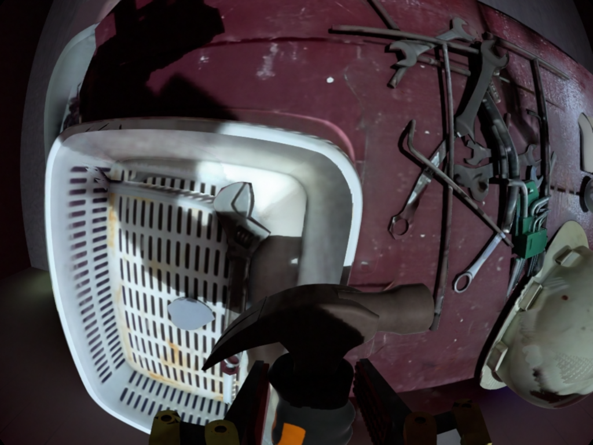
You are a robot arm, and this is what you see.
Query: distance camera the grey open-end wrench seen at (x=407, y=52)
A) 29.1 cm
B) 18.4 cm
C) 11.6 cm
Result: B
Query: how far away is the adjustable wrench seen at (x=242, y=247) from the camera in this shot
A) 21.6 cm
B) 11.4 cm
C) 40.9 cm
D) 77.4 cm
Result: A
Query: Report the depth value at the silver combination wrench seen at (x=417, y=192).
A) 12.8 cm
B) 35.8 cm
C) 59.6 cm
D) 21.4 cm
Result: D
